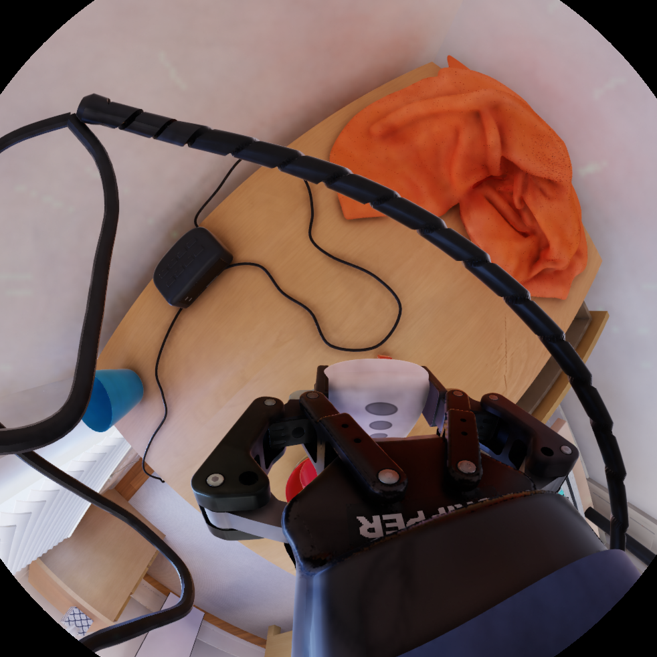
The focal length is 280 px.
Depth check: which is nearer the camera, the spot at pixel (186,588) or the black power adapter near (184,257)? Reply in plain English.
Looking at the spot at pixel (186,588) and the black power adapter near (184,257), the camera sits closer to the spot at pixel (186,588).
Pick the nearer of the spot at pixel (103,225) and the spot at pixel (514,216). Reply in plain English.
For the spot at pixel (103,225) versus the spot at pixel (514,216), closer to the camera is the spot at pixel (103,225).
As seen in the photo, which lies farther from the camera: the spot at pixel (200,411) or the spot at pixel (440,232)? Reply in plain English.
When the spot at pixel (200,411) and the spot at pixel (440,232) are compared by camera distance, the farther is the spot at pixel (200,411).
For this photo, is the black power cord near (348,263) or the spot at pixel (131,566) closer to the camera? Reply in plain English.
Between the black power cord near (348,263) and the spot at pixel (131,566), the one closer to the camera is the black power cord near (348,263).
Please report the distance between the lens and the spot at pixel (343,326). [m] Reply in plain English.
From the lens, the spot at pixel (343,326) is about 0.323 meters away.
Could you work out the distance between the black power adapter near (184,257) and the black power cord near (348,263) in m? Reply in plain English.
Going straight from the black power adapter near (184,257) to the black power cord near (348,263) covers 0.187 meters.
